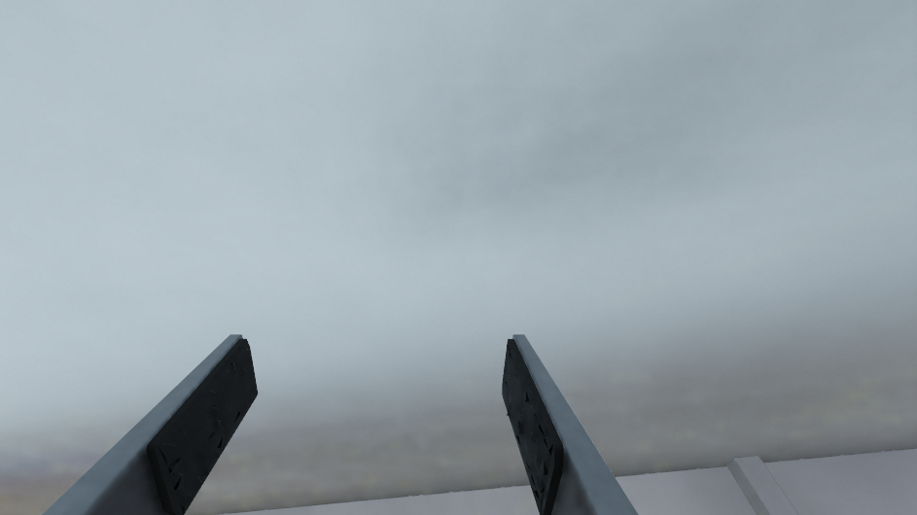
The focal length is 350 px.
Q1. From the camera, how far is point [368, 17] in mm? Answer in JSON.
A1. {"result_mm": 141}

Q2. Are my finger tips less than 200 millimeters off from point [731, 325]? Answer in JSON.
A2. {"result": false}

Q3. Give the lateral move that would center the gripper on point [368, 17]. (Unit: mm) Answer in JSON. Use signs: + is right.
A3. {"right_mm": -7}

